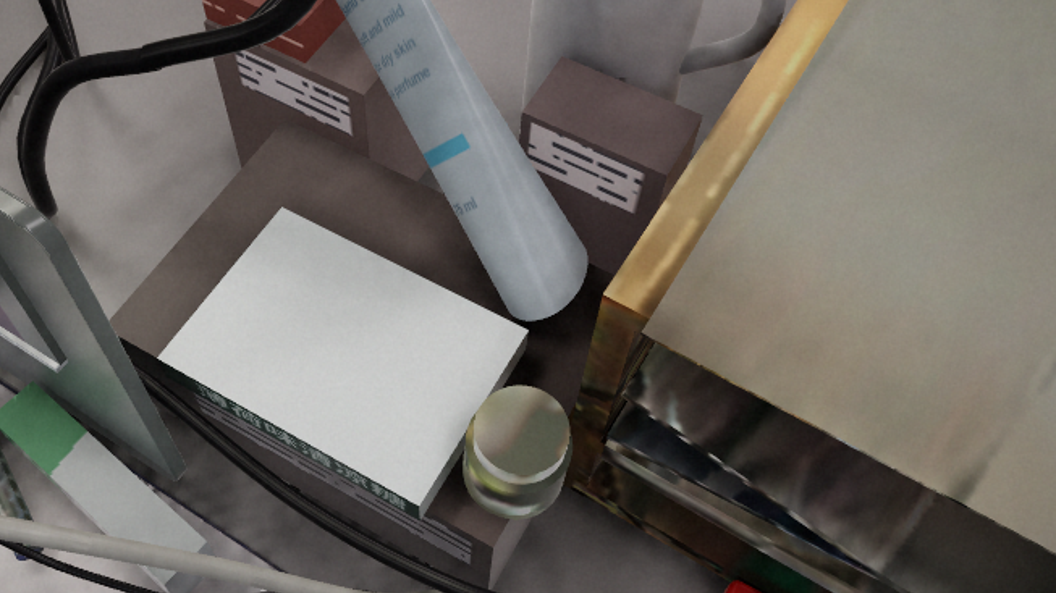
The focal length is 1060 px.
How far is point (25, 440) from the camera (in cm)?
37.3
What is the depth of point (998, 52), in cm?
32.5
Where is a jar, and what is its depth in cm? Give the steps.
Location: (510, 480)
Edge pixels: (504, 516), (530, 386)
Apparent span = √((530 - 504)² + (516 - 386)²) = 133 px
Real span ≈ 4.2 cm
Distance from the camera = focal length × real span / apparent span = 1060 × 4.2 / 133 = 33.5 cm
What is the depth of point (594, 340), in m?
0.300
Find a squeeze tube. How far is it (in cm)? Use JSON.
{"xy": [492, 186], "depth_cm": 34.8}
